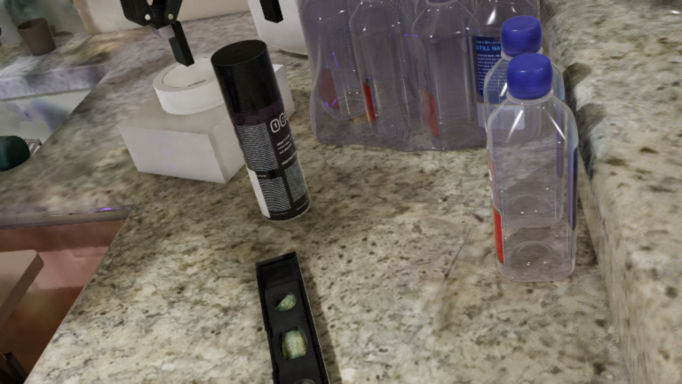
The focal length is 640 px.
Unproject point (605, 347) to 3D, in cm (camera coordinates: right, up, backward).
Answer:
(18.6, -10.9, -44.9)

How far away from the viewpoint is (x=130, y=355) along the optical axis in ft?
1.754

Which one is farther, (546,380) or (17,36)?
(17,36)

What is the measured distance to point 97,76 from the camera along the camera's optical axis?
3.694 ft

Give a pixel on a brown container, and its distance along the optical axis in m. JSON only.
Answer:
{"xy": [28, 32], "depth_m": 1.186}

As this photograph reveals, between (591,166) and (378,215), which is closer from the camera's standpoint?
(591,166)

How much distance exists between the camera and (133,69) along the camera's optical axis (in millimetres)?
1062

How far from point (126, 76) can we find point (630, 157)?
32.97 inches

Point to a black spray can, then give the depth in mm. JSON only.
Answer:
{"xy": [273, 162], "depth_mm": 599}

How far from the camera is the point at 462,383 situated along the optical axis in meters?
0.448

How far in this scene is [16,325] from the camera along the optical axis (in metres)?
0.972

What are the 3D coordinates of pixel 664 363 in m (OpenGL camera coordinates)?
(0.155, -0.082, -0.305)

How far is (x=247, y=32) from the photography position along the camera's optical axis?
1.098 meters

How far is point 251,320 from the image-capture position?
539mm

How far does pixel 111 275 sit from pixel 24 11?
0.878m

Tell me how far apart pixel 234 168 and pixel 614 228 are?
451 millimetres

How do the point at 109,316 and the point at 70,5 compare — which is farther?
the point at 70,5

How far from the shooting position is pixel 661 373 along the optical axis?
1.000 ft

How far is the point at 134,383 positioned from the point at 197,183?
10.90 inches
